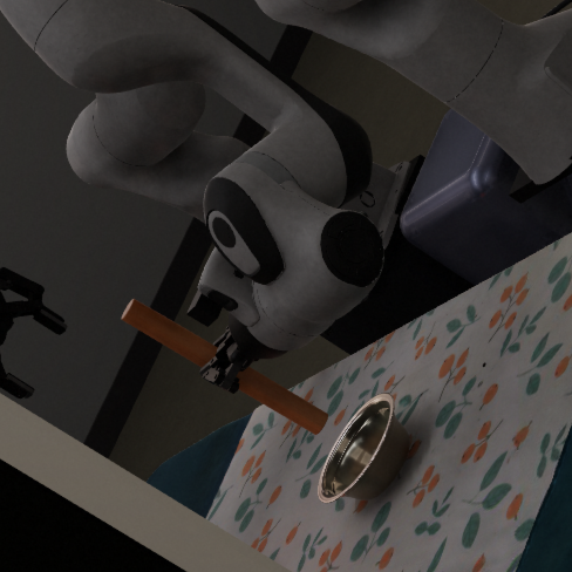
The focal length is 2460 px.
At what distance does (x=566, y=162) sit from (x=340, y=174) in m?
0.394

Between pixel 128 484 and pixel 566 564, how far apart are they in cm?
72.4

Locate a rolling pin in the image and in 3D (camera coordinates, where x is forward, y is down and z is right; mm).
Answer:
[168, 332], at (2536, 48, -122)

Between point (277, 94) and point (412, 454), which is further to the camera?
point (412, 454)

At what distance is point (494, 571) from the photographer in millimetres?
2245

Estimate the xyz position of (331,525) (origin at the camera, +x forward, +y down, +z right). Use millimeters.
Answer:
(2676, 261, 49)

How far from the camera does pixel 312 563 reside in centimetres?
265.9

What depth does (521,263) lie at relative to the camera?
2.628 m

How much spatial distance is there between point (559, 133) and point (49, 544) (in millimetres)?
1232

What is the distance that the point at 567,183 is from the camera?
2879 mm

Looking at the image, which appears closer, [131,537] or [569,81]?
[131,537]

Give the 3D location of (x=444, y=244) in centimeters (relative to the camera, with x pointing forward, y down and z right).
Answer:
(295.9, -5.0, 19.1)

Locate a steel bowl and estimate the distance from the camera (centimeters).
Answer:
[374, 455], 254.8 centimeters

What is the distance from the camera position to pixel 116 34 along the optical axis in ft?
7.601

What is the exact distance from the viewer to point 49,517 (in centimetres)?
151.2

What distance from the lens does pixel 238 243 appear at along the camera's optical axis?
2.297 meters

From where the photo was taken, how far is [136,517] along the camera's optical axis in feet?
4.937

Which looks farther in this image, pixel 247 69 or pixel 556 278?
pixel 556 278

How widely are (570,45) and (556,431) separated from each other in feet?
1.740
